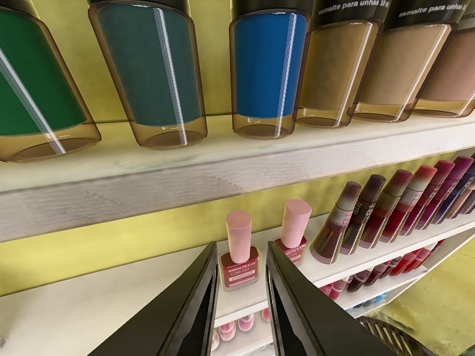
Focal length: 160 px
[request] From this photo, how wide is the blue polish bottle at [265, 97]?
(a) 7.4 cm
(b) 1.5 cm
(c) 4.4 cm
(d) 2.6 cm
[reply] (d)
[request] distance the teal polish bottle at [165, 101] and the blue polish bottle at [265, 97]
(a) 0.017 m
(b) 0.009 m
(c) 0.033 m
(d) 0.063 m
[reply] (c)
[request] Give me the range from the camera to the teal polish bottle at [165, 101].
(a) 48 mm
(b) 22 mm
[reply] (a)
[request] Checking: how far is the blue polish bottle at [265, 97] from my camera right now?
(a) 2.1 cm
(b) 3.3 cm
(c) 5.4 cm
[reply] (c)
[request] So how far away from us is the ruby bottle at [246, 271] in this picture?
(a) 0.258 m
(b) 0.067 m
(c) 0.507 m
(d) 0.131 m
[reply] (d)
